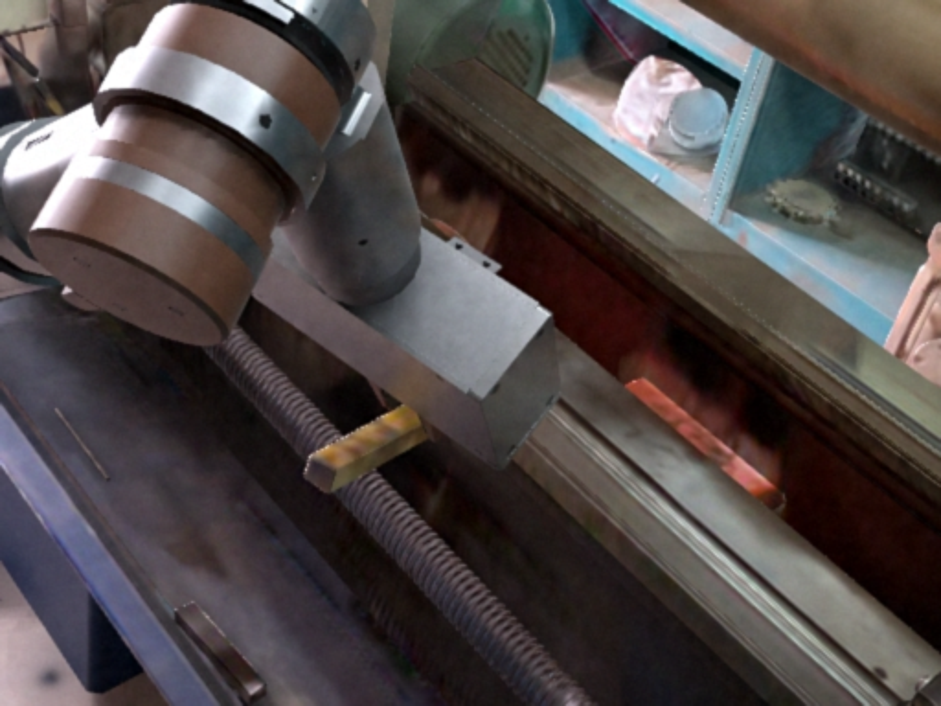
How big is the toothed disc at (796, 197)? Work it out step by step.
True size: about 8.9 cm
Endpoints: (776, 187), (831, 214)
Size in the image = sqrt((831 - 776)^2 + (214 - 187)^2) = 61 px
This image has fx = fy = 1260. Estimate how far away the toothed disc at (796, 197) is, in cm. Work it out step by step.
Distance = focal length * true size / size in the image = 1260 * 8.9 / 61 = 183.8 cm
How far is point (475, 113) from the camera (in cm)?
100.9
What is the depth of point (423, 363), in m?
0.46
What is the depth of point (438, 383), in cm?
46.7
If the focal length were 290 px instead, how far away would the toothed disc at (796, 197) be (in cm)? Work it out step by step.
Distance = focal length * true size / size in the image = 290 * 8.9 / 61 = 42.3 cm
